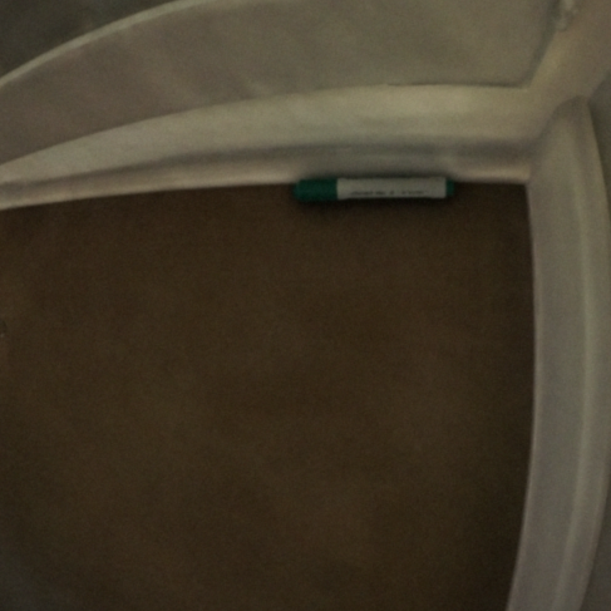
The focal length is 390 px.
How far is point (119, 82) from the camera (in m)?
0.180
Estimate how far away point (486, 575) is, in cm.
23.4
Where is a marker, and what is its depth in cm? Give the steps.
Location: (315, 188)
Edge pixels: (292, 190), (454, 186)
Apparent span = sqrt((454 - 292)**2 + (190 - 186)**2) = 162 px
Actual span ~ 12.3 cm
Distance = focal length * actual span / apparent span = 390 * 12.3 / 162 = 29.6 cm
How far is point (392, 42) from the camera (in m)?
0.175
